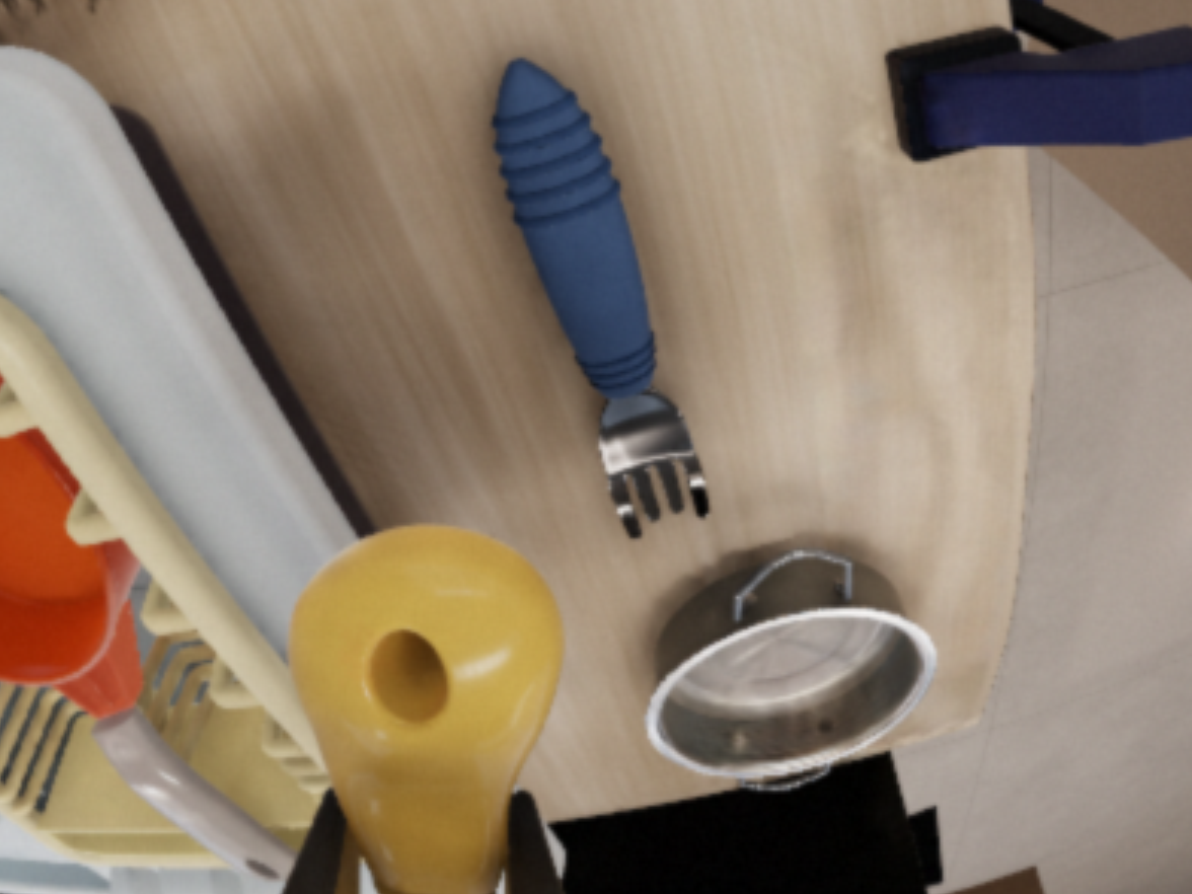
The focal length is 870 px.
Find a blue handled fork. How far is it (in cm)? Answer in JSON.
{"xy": [609, 302], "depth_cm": 19.1}
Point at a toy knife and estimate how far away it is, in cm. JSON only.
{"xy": [457, 679], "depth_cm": 6.9}
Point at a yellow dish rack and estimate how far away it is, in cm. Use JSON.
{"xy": [98, 822], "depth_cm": 21.7}
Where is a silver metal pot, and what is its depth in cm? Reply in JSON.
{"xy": [783, 694], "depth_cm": 31.0}
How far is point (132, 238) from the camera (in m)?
0.11
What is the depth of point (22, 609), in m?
0.21
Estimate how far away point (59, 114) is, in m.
0.10
